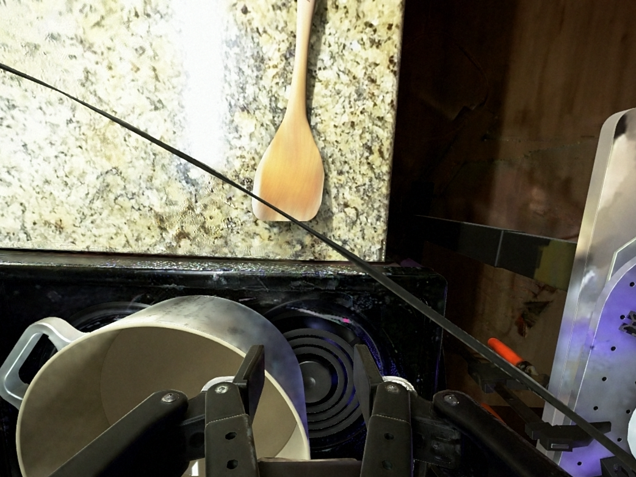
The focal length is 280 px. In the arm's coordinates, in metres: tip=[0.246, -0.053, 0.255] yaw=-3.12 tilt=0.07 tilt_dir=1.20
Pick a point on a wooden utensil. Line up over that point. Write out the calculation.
Wooden utensil: pixel (277, 181)
Going straight down, the gripper lands at: (311, 273)
Error right in the image ≈ -0.043 m
Error up in the image ≈ 0.107 m
Image right, in the arm's axes = (cos(yaw), sin(yaw)) = (cos(-3.12), sin(-3.12)) = (-1.000, -0.022)
Image up, in the arm's axes = (-sin(yaw), cos(yaw)) = (0.022, -1.000)
Move = error right × image right + error up × image up = -0.043 × (-1.000, -0.022) + 0.107 × (0.022, -1.000) = (0.045, -0.106) m
Target = tip + move = (0.246, -0.053) + (0.045, -0.106) = (0.291, -0.159) m
Length of the move = √(0.045² + (-0.106)²) = 0.115 m
Lined up before the move (within 0.02 m)? 0.115 ≥ 0.02, so no
